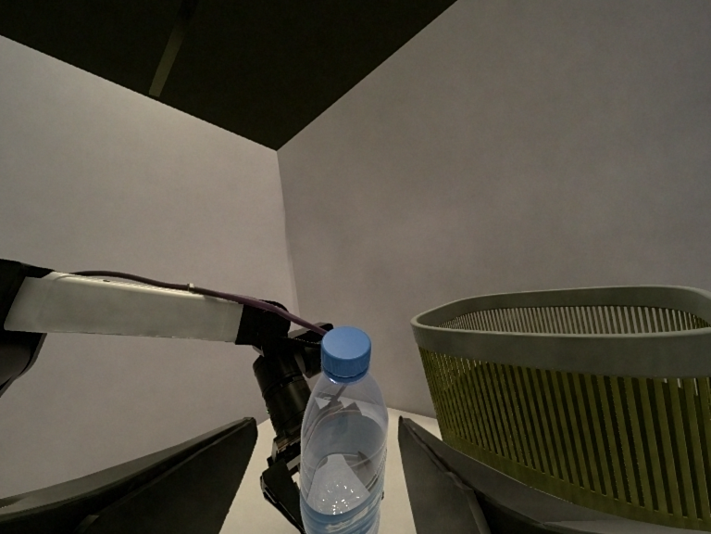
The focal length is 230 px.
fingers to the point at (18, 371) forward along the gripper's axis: 10.7 cm
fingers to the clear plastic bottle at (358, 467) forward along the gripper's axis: 2.4 cm
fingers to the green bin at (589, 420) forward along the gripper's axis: 15.6 cm
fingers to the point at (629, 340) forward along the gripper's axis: 4.2 cm
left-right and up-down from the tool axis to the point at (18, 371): left 32.0 cm, then down 8.2 cm
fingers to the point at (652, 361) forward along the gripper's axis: 3.5 cm
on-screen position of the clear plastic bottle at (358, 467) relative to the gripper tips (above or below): below
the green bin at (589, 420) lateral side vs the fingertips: right
